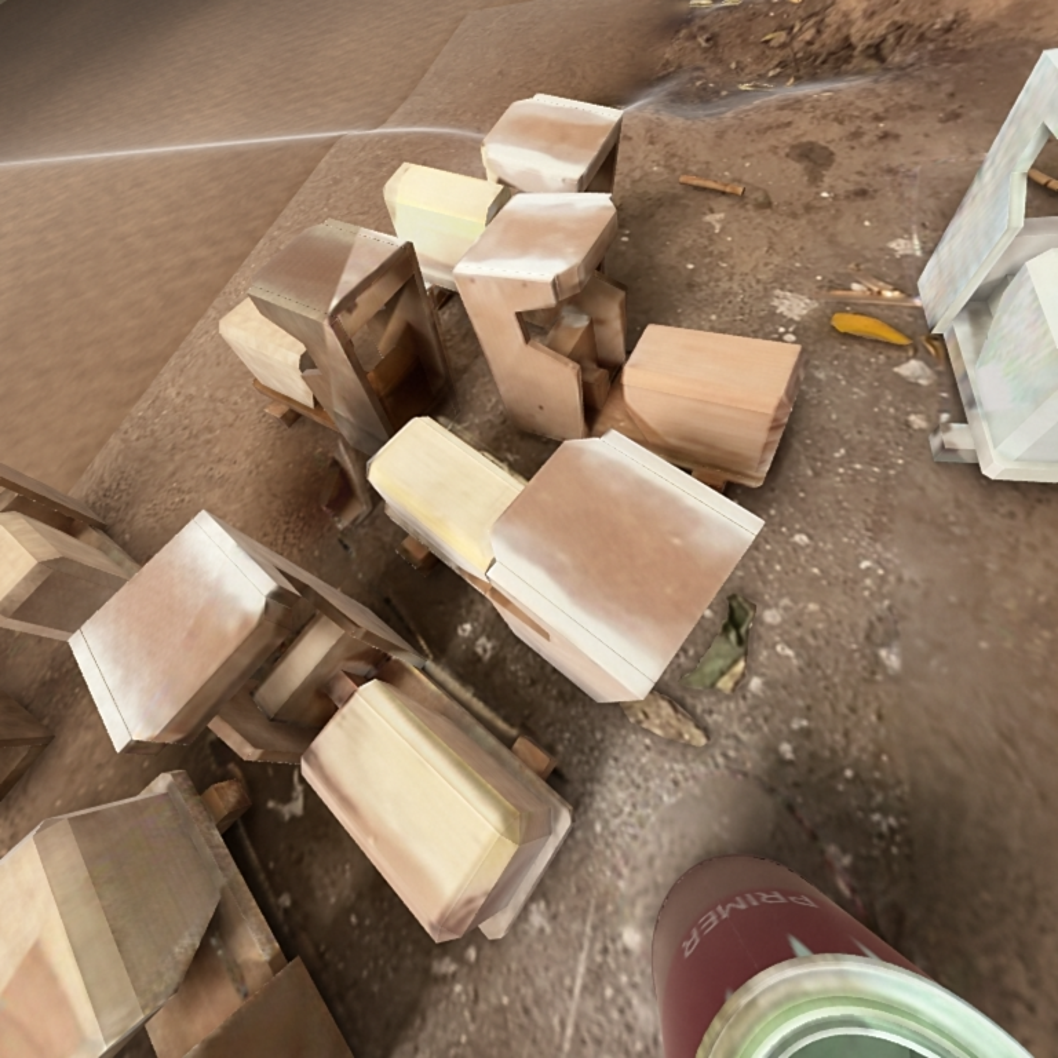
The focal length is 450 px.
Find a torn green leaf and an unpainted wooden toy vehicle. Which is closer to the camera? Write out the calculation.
Torn green leaf: at (728, 656), depth ≈ 32.1 cm
Unpainted wooden toy vehicle: at (447, 779), depth ≈ 22.9 cm
Comparison: 22.9 < 32.1
Closer: unpainted wooden toy vehicle
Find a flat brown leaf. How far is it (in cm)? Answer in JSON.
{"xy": [674, 728], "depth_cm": 30.8}
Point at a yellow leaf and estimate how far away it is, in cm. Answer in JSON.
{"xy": [852, 321], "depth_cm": 42.7}
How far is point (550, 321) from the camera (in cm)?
42.9
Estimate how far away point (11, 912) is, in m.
0.24
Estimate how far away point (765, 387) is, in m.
0.30
